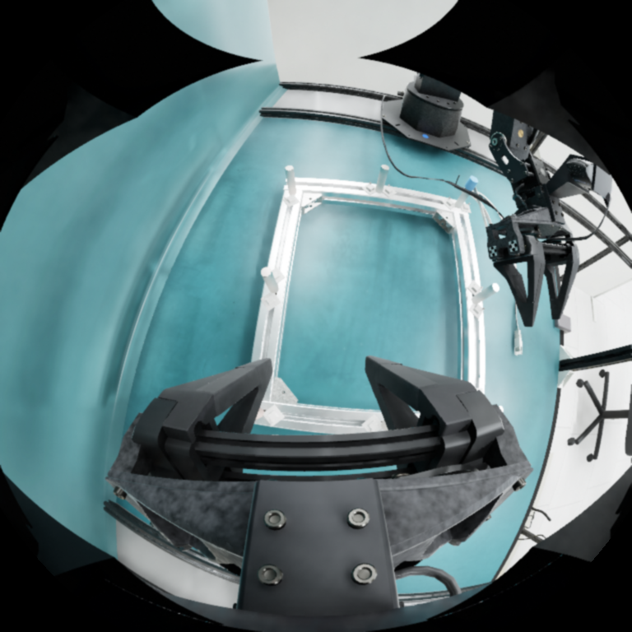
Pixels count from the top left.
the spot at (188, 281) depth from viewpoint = 13.9 in
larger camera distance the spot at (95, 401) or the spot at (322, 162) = the spot at (322, 162)
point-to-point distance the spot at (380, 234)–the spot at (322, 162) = 7.3 in
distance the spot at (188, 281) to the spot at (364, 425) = 12.5 in
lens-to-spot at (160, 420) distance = 2.9 in
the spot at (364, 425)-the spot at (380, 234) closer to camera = the spot at (364, 425)
